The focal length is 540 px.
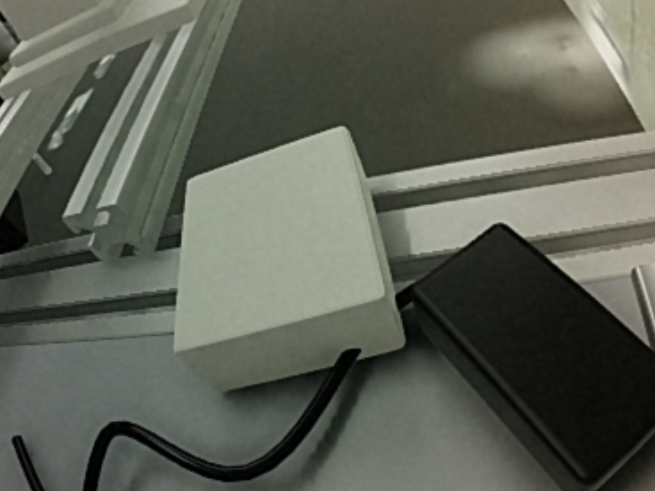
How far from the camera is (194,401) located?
0.160m

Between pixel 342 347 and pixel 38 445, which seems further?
pixel 38 445

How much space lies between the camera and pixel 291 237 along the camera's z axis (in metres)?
0.151

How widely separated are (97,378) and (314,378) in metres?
0.083

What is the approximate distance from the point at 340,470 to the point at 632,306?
93 mm

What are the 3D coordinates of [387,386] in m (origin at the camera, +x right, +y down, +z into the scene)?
(0.017, 0.039, 0.145)

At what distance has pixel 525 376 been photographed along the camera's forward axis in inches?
4.39

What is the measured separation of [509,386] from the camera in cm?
11.1

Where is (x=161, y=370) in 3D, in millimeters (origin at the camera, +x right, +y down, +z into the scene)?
(-56, 42, 171)

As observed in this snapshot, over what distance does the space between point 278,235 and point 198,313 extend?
32 millimetres

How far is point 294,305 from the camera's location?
13.6 cm

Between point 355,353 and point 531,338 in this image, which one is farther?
point 355,353

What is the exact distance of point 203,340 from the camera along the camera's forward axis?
0.451 feet

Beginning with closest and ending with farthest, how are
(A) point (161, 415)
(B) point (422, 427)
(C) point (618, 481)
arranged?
(C) point (618, 481) < (B) point (422, 427) < (A) point (161, 415)

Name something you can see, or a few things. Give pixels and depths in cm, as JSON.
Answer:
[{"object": "small white box", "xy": [280, 235], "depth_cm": 15.3}]

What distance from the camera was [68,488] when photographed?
0.496 ft

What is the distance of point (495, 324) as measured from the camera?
122 millimetres

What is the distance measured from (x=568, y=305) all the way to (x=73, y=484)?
0.520ft
